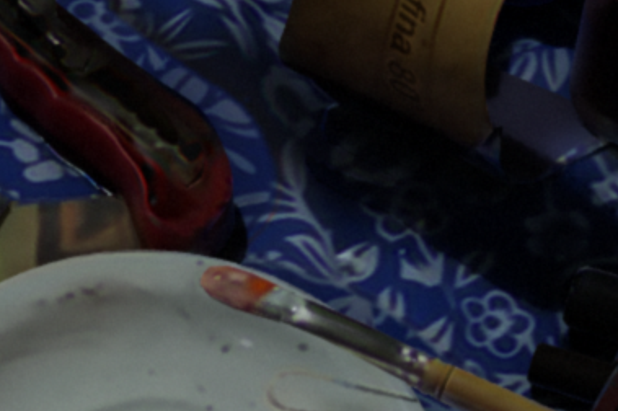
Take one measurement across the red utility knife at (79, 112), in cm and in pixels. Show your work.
Actual size ~ 3.4 cm
Endpoints: (47, 145), (131, 62)
Size in pixels = sqrt((131 - 47)**2 + (145 - 62)**2) = 118 px
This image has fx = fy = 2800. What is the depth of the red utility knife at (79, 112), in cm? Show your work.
Distance from the camera = focal length * actual size / size in pixels = 2800 * 3.4 / 118 = 80.7 cm
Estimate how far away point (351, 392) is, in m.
0.743
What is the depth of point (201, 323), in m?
0.752
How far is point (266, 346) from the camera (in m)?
0.751
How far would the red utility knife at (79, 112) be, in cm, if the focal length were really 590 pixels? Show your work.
Distance from the camera = focal length * actual size / size in pixels = 590 * 3.4 / 118 = 17.0 cm
